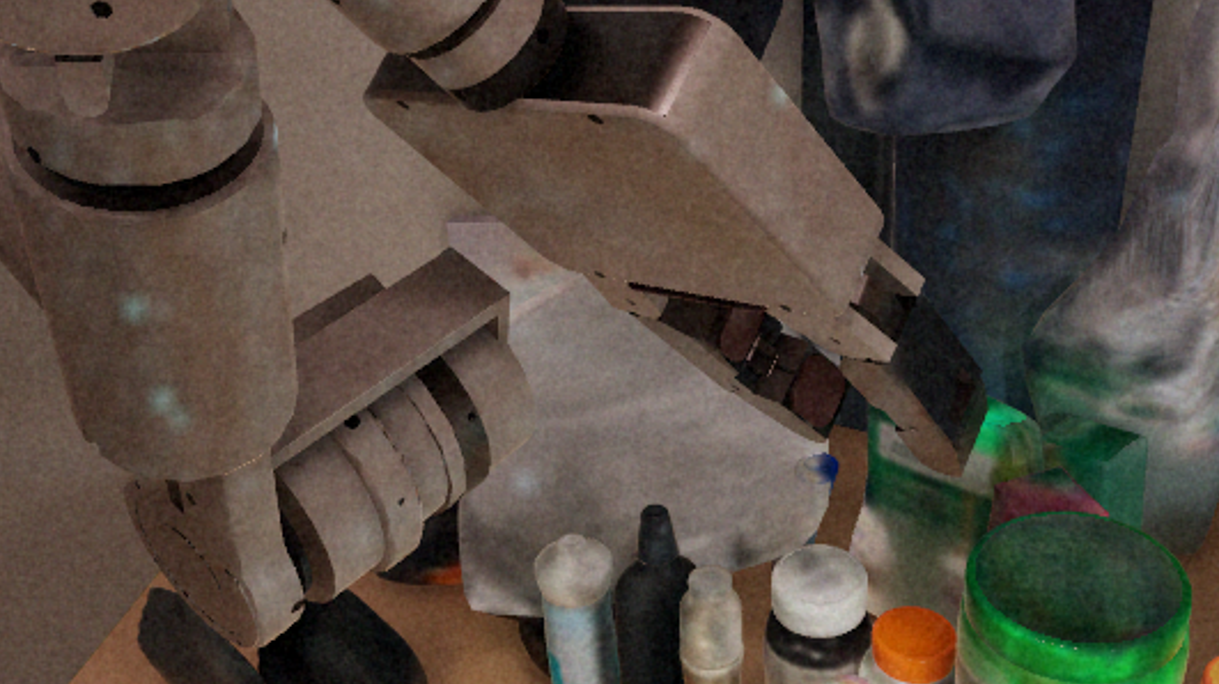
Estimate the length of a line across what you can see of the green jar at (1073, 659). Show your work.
True span ≈ 9.4 cm
Endpoints: (955, 653), (1186, 665)
Span in pixels = √((1186 - 955)² + (665 - 653)²) = 231 px
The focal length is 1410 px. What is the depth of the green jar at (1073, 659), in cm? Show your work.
Distance = focal length × true span / span in pixels = 1410 × 9.4 / 231 = 57.4 cm
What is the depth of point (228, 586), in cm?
53.0
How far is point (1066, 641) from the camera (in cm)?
56.1
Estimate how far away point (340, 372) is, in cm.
53.9
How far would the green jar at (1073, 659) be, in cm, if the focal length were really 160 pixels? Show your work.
Distance = focal length × true span / span in pixels = 160 × 9.4 / 231 = 6.5 cm
